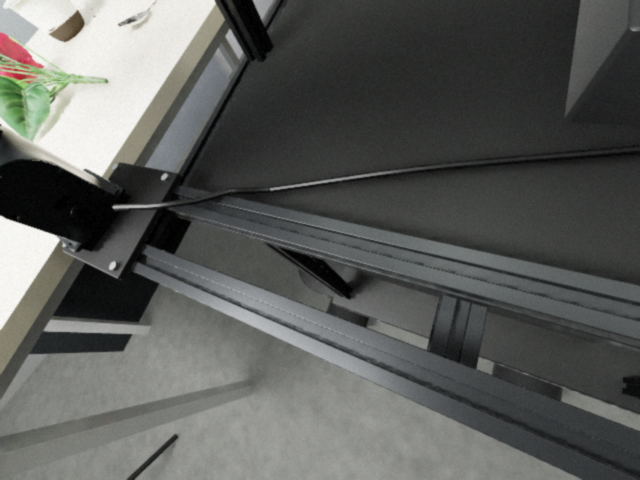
Question: How far apart, point to point, are the artificial anthurium plant at x=22, y=116 and the point at x=465, y=212? Tell me briefly.
Answer: Roughly 0.694 m.

Question: Check: the artificial anthurium plant at x=22, y=116 nearer than 0.2 m to camera?
Answer: nope

Question: Determine whether the point at x=41, y=304 is positioned farther from the camera than the point at x=465, y=212.
Answer: yep

Question: Which has the lower depth value, the point at x=530, y=107 or the point at x=120, y=83? Answer in a sentence.
Answer: The point at x=530, y=107 is closer.

Question: Quick one: depth of the point at x=505, y=341? Answer in a sentence.
Answer: It's about 0.556 m away.

Question: Let me check the distance from the point at x=377, y=6 to the point at x=154, y=143. Tell me briefly.
Answer: Best guess: 0.405 m.

Question: Determine whether the point at x=154, y=143 or the point at x=377, y=6 is closer to the camera. Answer in a sentence.
Answer: It's the point at x=377, y=6.

Question: In the actual world, the point at x=120, y=83 is how far from the point at x=41, y=304? Tell me briefly.
Answer: Roughly 0.362 m in a straight line.

